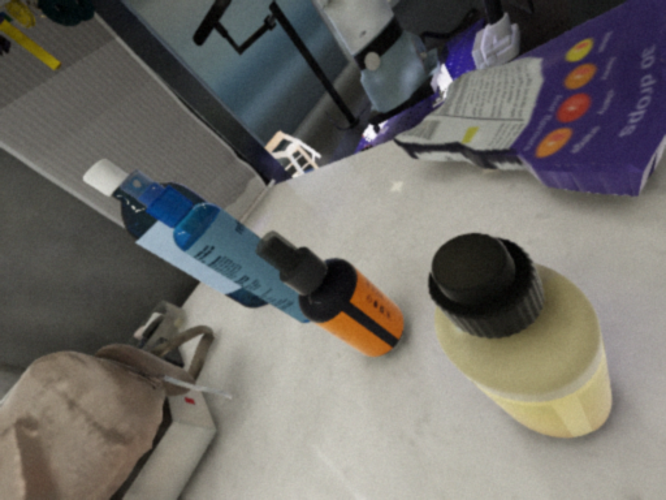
[INFO] sensor-to-crumpled taupe cloth near 66,440 distance: 179 mm
[INFO] range to point 539,215: 179 mm
[INFO] the orange bottle near 362,324 distance from viewpoint: 163 mm
[INFO] camera-to-point 8,347 distance: 467 mm
[INFO] point 412,146 depth: 267 mm
[INFO] point 651,195 depth: 144 mm
[INFO] point 545,69 z distance from camera: 211 mm
